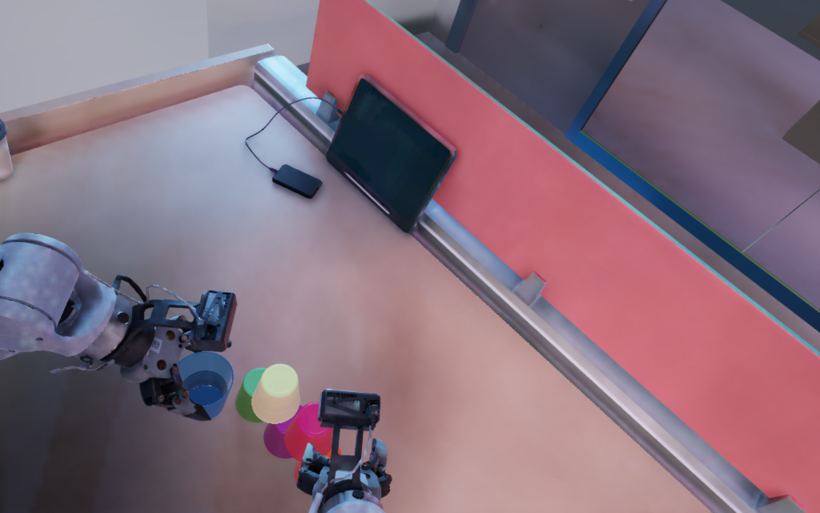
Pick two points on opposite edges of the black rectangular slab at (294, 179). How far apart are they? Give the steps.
Actual size ≈ 13.1 cm
Endpoints: (269, 168), (317, 190)
Size in pixels = √((317 − 269)² + (190 − 168)²) = 53 px
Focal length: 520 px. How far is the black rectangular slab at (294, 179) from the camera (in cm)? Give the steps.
Distance from the camera = focal length × actual size / size in pixels = 520 × 13.1 / 53 = 128.5 cm
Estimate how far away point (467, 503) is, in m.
0.928
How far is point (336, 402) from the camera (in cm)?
58.5
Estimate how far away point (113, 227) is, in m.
1.071
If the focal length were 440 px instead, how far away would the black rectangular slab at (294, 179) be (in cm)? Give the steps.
Distance from the camera = focal length × actual size / size in pixels = 440 × 13.1 / 53 = 108.8 cm
